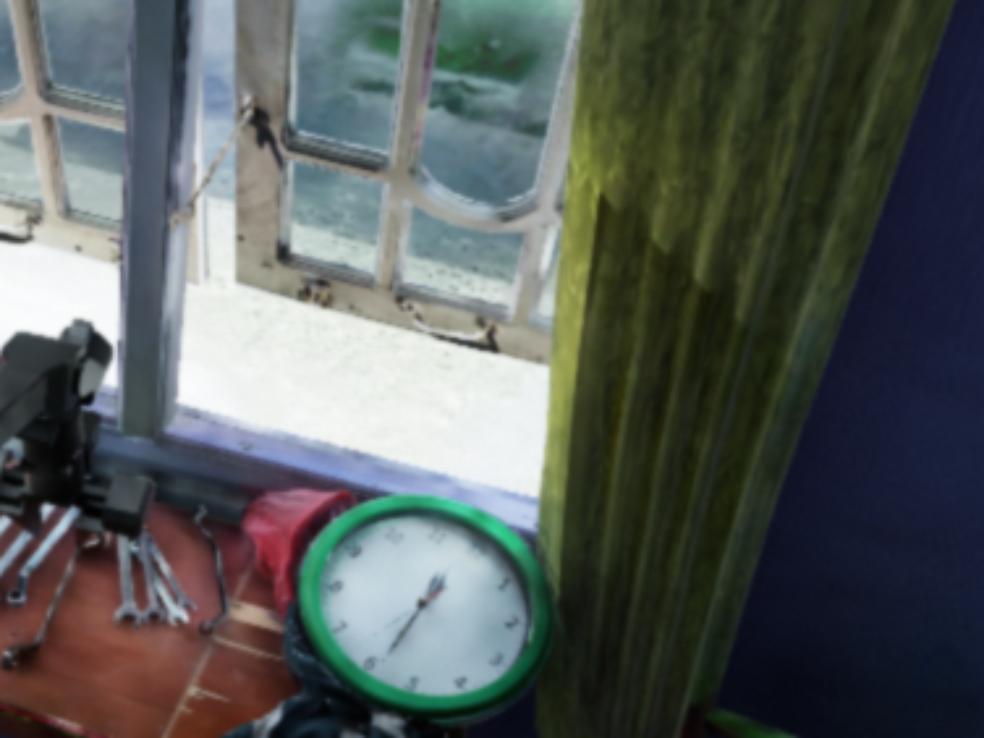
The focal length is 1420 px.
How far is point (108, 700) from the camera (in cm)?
141.7
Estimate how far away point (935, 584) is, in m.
1.50
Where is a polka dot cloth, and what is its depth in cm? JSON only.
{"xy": [302, 734], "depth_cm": 138.8}
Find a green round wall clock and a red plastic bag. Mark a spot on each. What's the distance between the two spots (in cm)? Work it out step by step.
Green round wall clock: pixel (448, 632), depth ≈ 148.2 cm
Red plastic bag: pixel (276, 522), depth ≈ 153.3 cm
Gap in the image plane ≈ 21.4 cm
Depth gap = 153.3 − 148.2 = 5.1 cm
Distance = √(gap in the image plane² + depth gap²) = √(21.4² + 5.1²) = 22.0 cm
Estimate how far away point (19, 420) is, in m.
1.16
